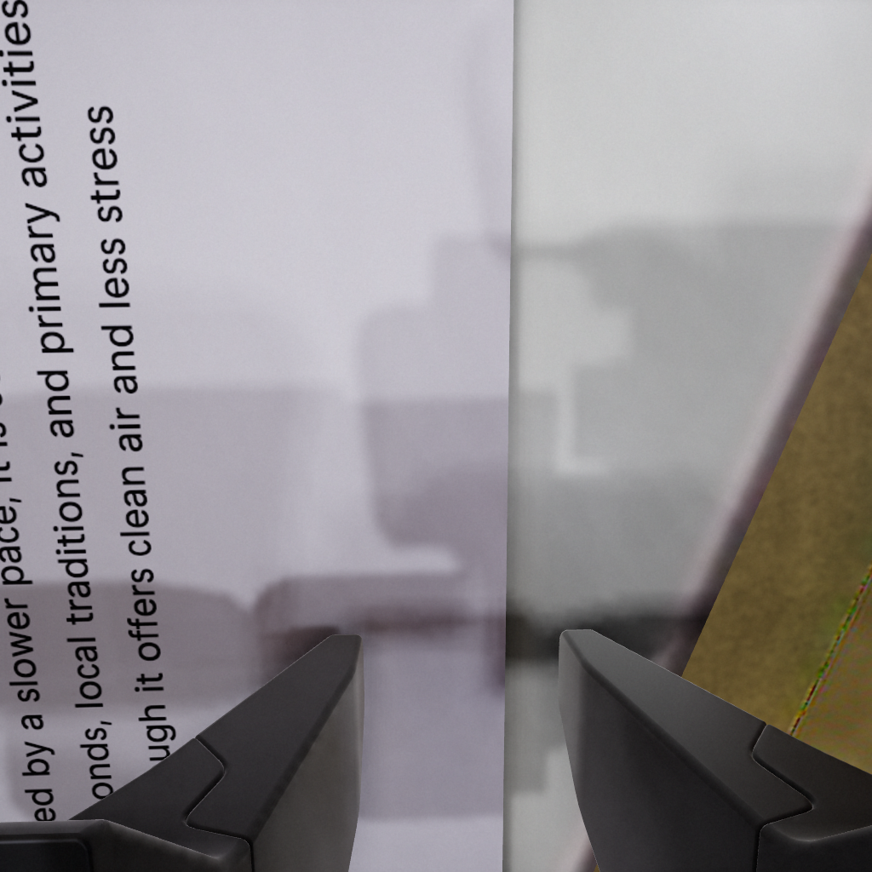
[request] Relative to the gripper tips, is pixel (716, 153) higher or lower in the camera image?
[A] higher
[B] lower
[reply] [A]
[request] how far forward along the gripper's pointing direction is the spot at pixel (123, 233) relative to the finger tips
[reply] 7 mm
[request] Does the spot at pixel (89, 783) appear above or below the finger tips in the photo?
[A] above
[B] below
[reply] [B]
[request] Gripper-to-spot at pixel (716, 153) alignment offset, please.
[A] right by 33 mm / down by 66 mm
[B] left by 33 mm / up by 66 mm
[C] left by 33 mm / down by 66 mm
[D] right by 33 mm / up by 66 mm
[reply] [D]
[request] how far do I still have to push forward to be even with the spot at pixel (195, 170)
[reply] 7 mm
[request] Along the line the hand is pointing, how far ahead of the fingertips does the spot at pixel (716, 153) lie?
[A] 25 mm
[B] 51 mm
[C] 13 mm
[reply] [C]
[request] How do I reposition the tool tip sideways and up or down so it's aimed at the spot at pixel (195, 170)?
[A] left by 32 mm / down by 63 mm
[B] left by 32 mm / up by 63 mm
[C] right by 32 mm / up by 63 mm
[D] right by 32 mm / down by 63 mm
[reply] [B]
